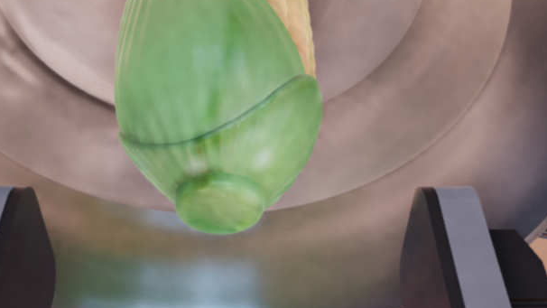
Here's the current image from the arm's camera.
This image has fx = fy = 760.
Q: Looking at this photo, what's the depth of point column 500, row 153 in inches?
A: 5.4
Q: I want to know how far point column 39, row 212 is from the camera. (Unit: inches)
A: 4.0
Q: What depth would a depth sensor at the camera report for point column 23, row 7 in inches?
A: 5.8
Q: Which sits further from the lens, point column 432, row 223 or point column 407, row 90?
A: point column 407, row 90
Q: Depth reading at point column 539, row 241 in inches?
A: 67.4
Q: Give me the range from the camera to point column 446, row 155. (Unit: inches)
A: 6.0
